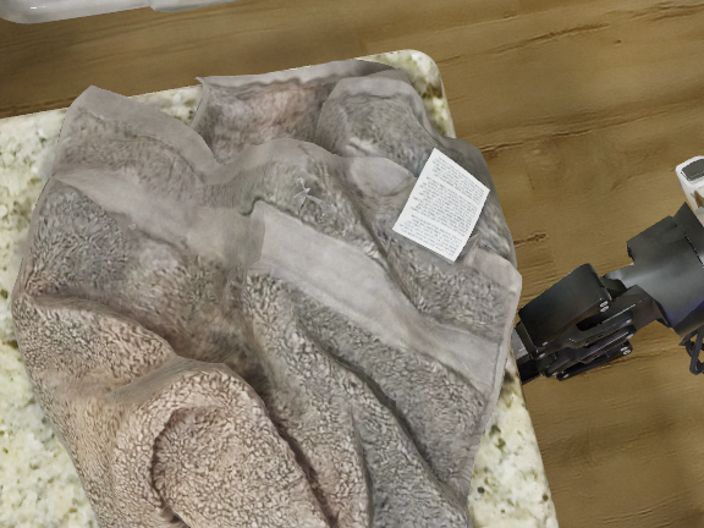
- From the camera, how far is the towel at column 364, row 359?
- about 0.96 meters
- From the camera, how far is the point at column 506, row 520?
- about 0.98 meters
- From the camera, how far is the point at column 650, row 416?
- about 1.89 meters
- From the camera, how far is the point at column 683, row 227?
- about 1.06 meters
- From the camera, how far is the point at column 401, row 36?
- about 2.06 meters
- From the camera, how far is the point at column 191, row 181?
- about 1.05 meters
